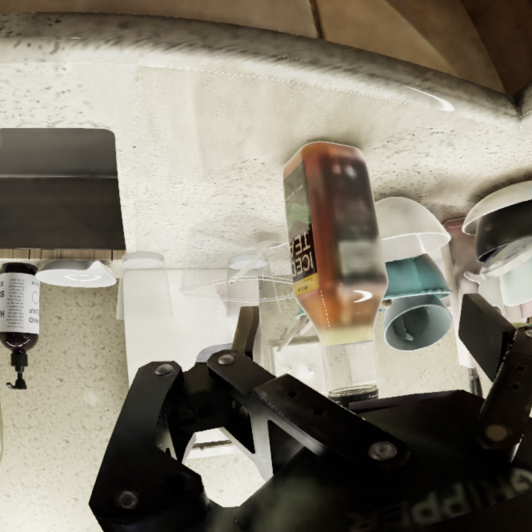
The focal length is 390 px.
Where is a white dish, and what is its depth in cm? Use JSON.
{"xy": [51, 274], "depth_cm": 58.5}
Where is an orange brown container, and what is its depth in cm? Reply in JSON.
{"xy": [332, 218], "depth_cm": 29.0}
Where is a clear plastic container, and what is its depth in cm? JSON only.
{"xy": [209, 257], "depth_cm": 43.3}
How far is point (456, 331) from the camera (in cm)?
61.1
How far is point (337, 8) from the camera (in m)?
0.300
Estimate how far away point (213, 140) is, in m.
0.296
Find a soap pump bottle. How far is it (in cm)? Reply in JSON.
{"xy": [22, 332], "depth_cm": 51.7}
